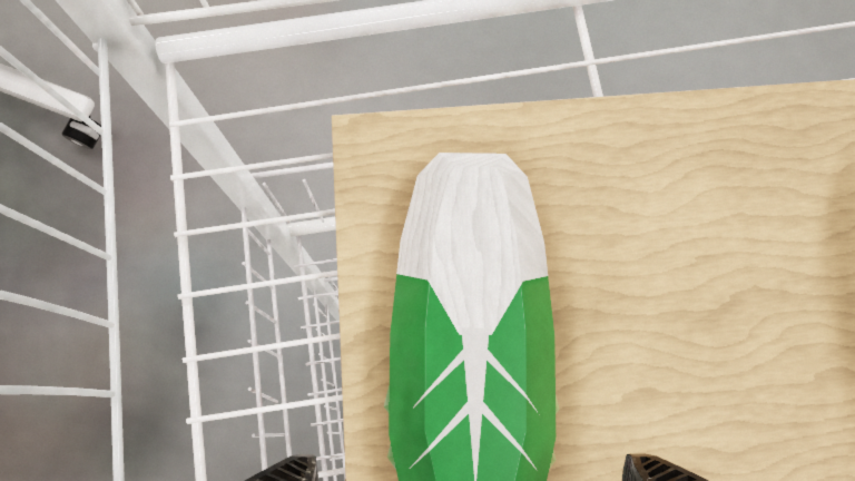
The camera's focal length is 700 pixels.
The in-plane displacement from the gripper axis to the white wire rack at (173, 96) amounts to 11 cm left and 9 cm up.
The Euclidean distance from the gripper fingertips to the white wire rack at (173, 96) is 18 cm.
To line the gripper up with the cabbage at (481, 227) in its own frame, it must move 6 cm up.
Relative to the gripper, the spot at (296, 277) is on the left.
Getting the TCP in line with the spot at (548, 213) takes 3 cm right and 5 cm up.
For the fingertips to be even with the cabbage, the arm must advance 3 cm.
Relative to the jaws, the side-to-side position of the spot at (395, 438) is 2 cm left.
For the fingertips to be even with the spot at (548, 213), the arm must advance 7 cm.
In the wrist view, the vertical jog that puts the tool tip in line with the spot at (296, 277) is 3 cm up.
